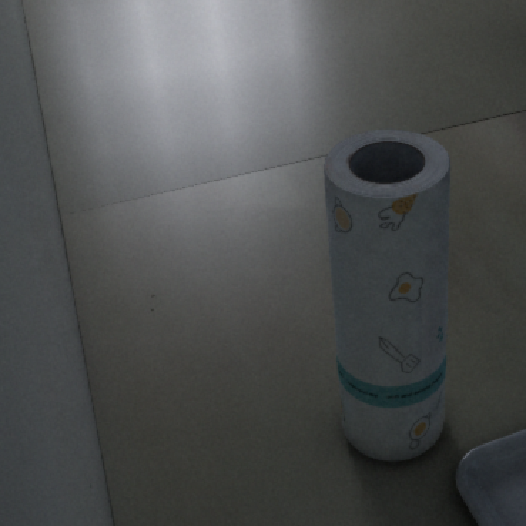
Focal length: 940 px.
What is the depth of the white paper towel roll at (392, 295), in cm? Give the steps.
Physical size ≈ 7.9 cm
Edge pixels: (332, 295), (447, 295)
Apparent size = 447 − 332 = 115 px
Depth = focal length × physical size / apparent size = 940 × 7.9 / 115 = 64.6 cm
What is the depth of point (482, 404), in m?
0.754
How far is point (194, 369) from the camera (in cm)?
79.4
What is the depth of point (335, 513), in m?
0.675
